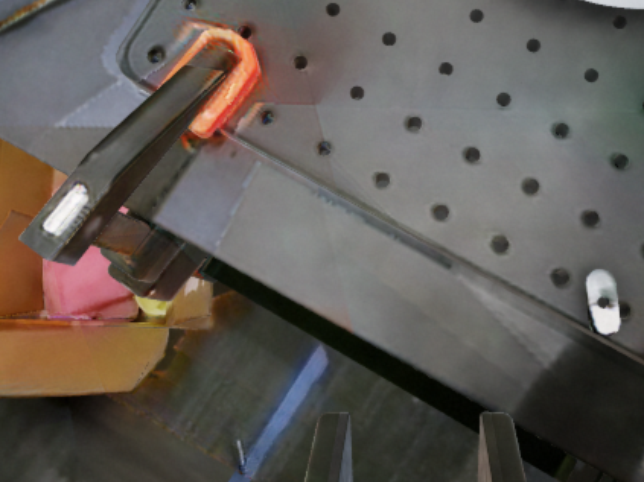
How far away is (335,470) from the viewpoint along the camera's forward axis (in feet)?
0.451

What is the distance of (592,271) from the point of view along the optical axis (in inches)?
10.39

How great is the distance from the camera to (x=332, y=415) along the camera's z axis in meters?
0.153

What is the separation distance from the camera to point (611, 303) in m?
0.261

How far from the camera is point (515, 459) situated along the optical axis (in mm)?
136

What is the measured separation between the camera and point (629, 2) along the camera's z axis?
24.1 centimetres

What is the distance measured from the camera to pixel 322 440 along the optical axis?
14.6cm
